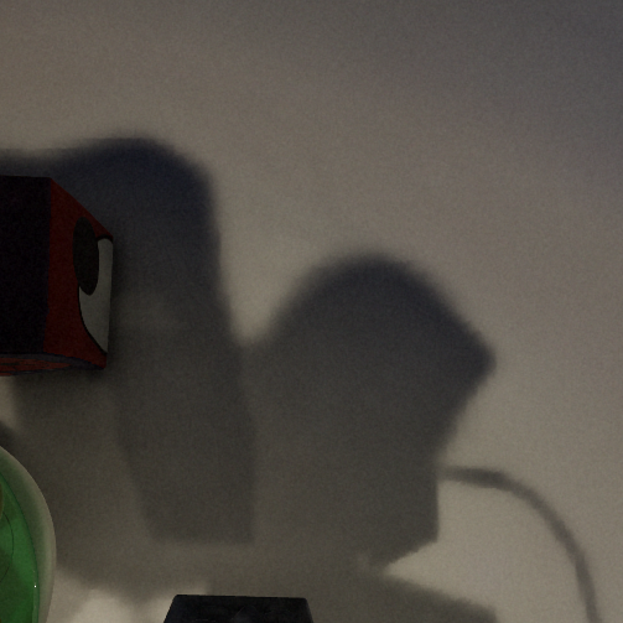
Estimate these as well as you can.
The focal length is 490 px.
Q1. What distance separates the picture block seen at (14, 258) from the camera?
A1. 0.186 meters.

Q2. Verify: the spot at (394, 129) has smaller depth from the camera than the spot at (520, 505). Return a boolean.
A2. False

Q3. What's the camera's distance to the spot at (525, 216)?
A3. 0.311 meters.

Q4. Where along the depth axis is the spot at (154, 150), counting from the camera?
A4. 0.292 meters.

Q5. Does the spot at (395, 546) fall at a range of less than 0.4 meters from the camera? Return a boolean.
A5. True

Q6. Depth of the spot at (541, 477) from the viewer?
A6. 0.277 meters.

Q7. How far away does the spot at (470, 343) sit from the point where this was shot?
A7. 0.289 meters.

